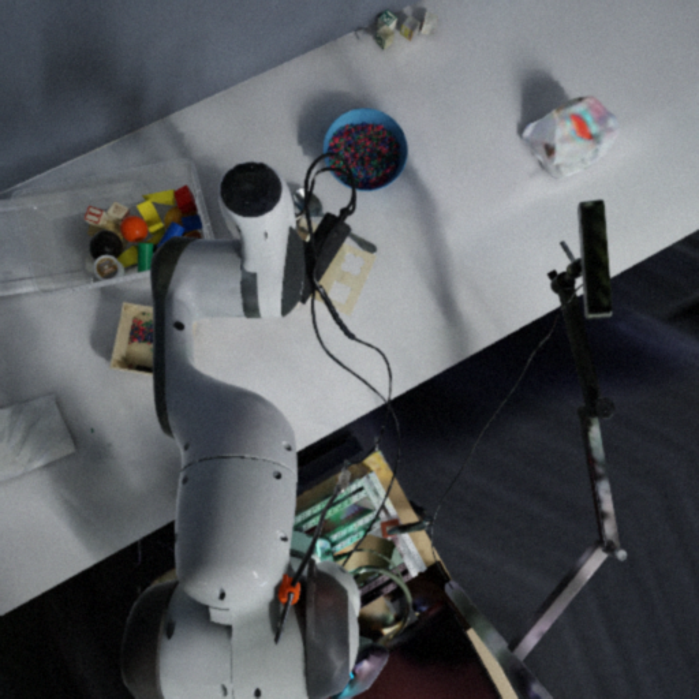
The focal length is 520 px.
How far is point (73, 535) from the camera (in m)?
1.025
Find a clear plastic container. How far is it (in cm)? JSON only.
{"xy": [60, 246], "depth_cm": 106.0}
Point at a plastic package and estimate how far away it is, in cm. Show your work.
Pixel: (564, 142)
Edge pixels: (557, 108), (592, 165)
Span in pixels = √((592 - 557)² + (165 - 108)²) = 67 px
Real span ≈ 14.1 cm
Distance from the camera = focal length × real span / span in pixels = 520 × 14.1 / 67 = 109.4 cm
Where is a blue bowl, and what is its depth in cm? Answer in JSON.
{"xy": [367, 112], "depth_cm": 109.2}
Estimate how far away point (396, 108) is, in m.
1.170
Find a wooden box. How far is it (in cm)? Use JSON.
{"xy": [122, 358], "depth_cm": 105.1}
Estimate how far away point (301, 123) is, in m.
1.150
